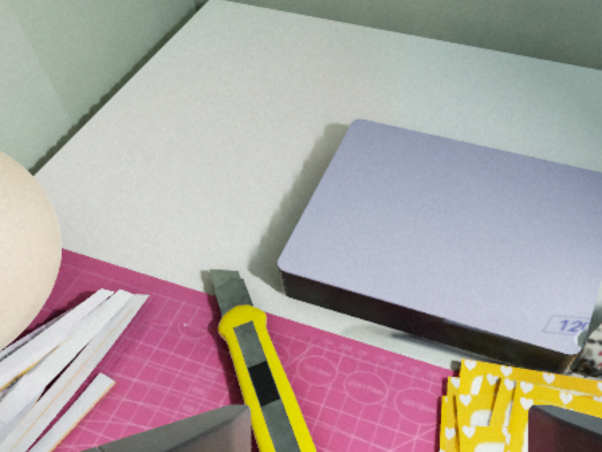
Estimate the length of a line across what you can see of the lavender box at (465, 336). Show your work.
Real size ≈ 16.2 cm
Edge pixels: (281, 284), (569, 366)
Size in pixels = sqrt((569 - 281)^2 + (366 - 284)^2) = 299 px
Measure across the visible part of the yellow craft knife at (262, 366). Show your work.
Real size ≈ 2.2 cm
Edge pixels: (237, 376), (279, 360)
Size in pixels = sqrt((279 - 237)^2 + (376 - 360)^2) = 45 px
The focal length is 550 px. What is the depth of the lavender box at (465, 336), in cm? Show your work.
Distance from the camera = focal length * real size / size in pixels = 550 * 16.2 / 299 = 29.8 cm
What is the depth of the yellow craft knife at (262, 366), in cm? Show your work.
Distance from the camera = focal length * real size / size in pixels = 550 * 2.2 / 45 = 26.9 cm
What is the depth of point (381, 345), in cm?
30.9
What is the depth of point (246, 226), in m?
0.364
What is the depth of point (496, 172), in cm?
35.2
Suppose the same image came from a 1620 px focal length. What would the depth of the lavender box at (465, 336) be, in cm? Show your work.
Distance from the camera = focal length * real size / size in pixels = 1620 * 16.2 / 299 = 87.8 cm
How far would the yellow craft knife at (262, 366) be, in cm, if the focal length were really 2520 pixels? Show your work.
Distance from the camera = focal length * real size / size in pixels = 2520 * 2.2 / 45 = 123.2 cm
